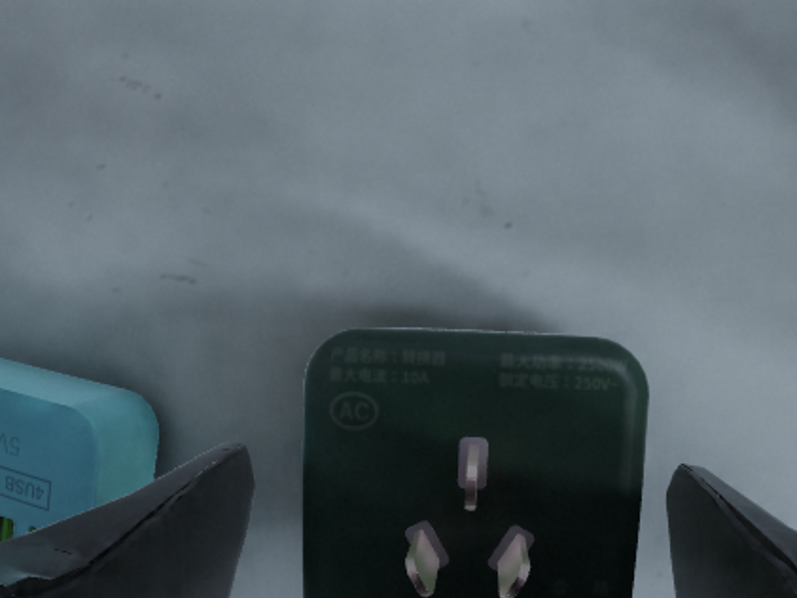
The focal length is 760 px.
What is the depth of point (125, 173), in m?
0.176
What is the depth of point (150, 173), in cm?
17.6
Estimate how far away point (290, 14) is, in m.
0.170
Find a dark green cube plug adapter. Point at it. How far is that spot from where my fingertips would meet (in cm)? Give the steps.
Where the fingertips would meet: pixel (462, 450), depth ≈ 14.1 cm
Dark green cube plug adapter: pixel (485, 551), depth ≈ 12.1 cm
Forward = object depth - fingertip depth = 12.1 - 14.1 = -2.0 cm
Right of the fingertips ≈ 0.3 cm
Down from the fingertips ≈ 1.5 cm
Distance = √(forward² + right² + down²) = √((-2.0)² + 0.3² + 1.5²) = 2.5 cm
